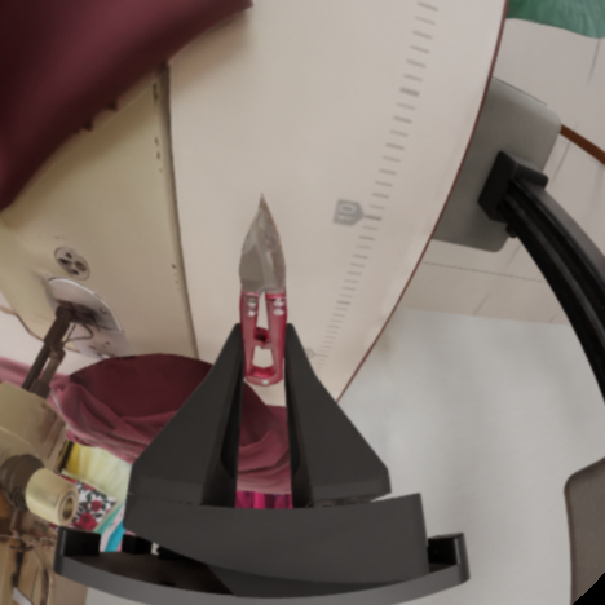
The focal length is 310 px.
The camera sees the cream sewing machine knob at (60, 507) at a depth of 7.3 centimetres.
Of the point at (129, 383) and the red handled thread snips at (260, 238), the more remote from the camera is the point at (129, 383).
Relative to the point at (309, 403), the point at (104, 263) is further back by 5.2 centimetres.
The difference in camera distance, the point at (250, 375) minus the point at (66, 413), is -12.2 centimetres.
